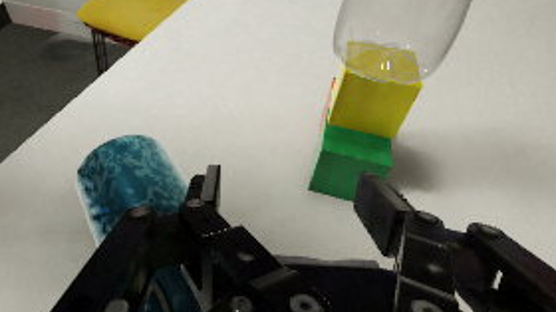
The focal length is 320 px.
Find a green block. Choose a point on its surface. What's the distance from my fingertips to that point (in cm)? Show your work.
Where the fingertips would meet: at (288, 181), depth: about 16.7 cm
Green block: at (336, 150), depth: about 22.8 cm
Forward = object depth - fingertip depth = 22.8 - 16.7 = 6.1 cm
Right of the fingertips: about 4.6 cm
Down from the fingertips: about -1.3 cm
Total distance = sqrt(forward^2 + right^2 + down^2) = sqrt(6.1^2 + 4.6^2 + (-1.3)^2) = 7.7 cm
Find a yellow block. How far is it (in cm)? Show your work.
Pixel: (380, 118)
Opposite edges: (331, 93), (408, 111)
Apparent size = sqrt((408 - 331)^2 + (111 - 93)^2) = 79 px
True size: about 5.3 cm
Distance = focal length * true size / apparent size = 320 * 5.3 / 79 = 21.5 cm
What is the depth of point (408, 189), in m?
0.27
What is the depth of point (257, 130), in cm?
31.2
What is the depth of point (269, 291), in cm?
6.9
